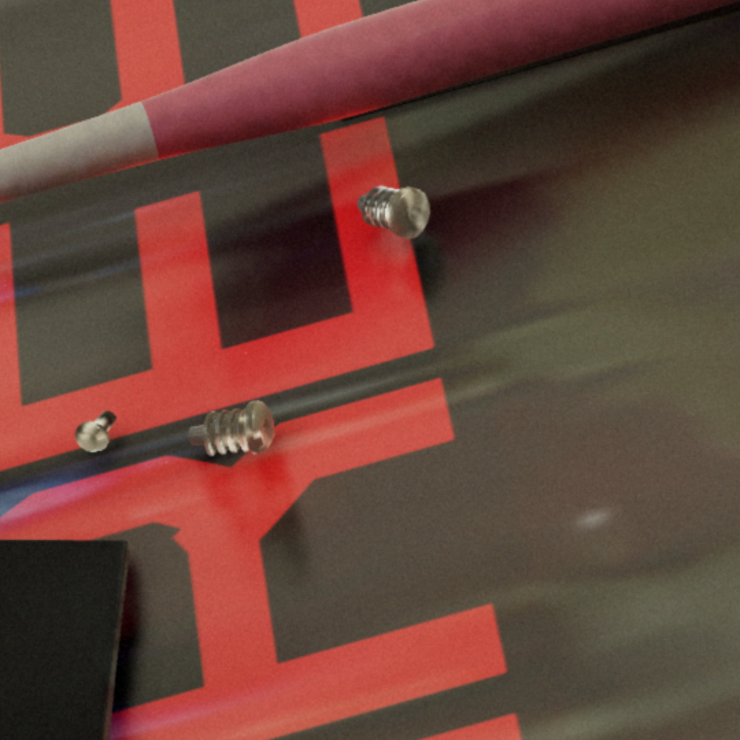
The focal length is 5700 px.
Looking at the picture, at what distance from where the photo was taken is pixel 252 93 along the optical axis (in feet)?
1.992

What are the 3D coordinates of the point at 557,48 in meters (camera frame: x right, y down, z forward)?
(0.020, -0.035, 0.613)

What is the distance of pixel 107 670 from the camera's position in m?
0.522

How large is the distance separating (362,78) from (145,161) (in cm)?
2.5

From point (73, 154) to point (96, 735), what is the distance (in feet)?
0.364

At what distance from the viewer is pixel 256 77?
60.8cm

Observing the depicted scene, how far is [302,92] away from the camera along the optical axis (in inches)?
23.91

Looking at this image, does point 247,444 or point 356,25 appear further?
point 356,25

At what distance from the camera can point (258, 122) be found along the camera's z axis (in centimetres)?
60.8

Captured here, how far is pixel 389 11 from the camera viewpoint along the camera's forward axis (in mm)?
613

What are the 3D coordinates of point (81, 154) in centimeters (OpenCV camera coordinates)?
(-3.1, -2.3, 60.7)

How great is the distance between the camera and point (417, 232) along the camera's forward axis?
0.592 meters

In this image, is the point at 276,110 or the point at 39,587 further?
the point at 276,110

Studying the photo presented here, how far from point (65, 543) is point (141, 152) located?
0.072 m

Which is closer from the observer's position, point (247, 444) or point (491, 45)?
point (247, 444)

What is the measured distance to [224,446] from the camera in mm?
558
